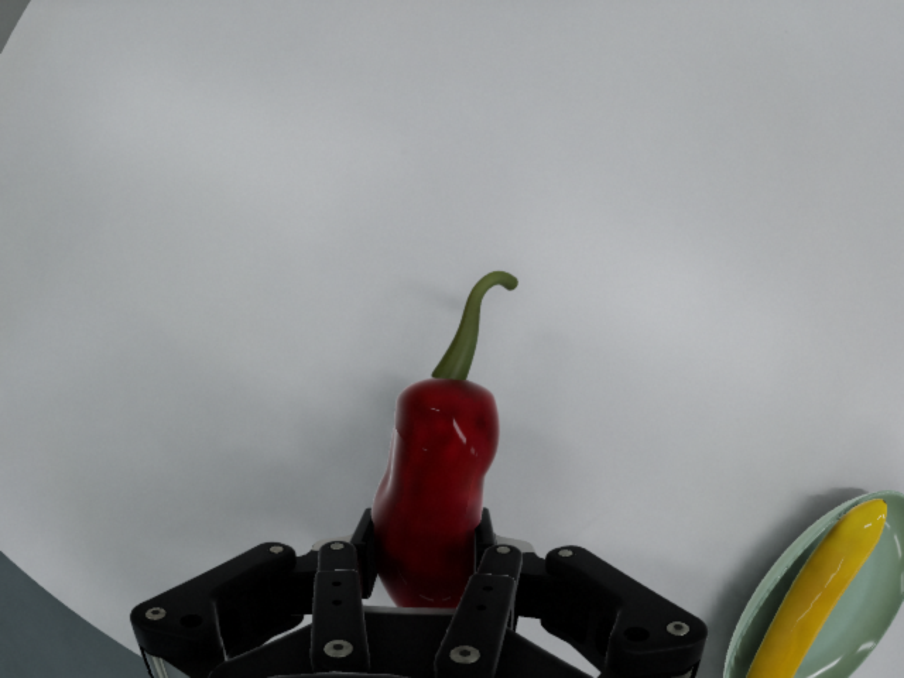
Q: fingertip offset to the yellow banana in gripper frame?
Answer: It's 9.1 in to the right, 2.9 in down and 0.5 in forward.
